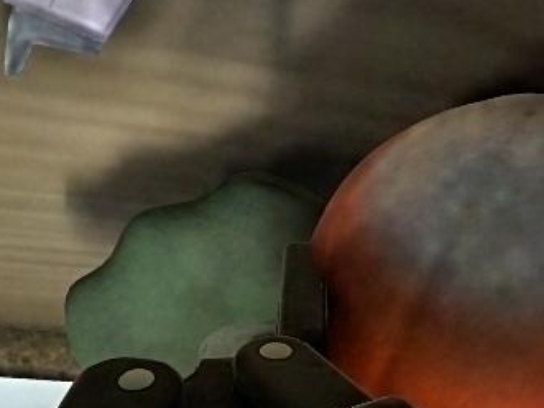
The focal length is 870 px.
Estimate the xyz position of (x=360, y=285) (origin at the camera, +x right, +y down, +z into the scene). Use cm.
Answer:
(1.4, 1.3, 13.6)

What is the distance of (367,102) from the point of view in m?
0.18

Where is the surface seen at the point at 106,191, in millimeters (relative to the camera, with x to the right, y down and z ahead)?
(-38, -3, 202)

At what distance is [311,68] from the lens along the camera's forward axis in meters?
0.17

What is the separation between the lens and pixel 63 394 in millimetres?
257

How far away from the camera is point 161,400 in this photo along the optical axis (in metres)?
0.11

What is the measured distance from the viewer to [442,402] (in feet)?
0.41

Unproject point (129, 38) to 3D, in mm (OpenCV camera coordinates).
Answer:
(-27, -31, 162)

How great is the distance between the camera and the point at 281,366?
0.377 feet

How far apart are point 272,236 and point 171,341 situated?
1.26 inches

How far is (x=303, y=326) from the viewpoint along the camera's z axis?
0.424 ft

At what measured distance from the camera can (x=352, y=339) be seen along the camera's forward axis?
13.6cm

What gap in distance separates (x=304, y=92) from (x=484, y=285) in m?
0.07

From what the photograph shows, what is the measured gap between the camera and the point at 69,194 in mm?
203
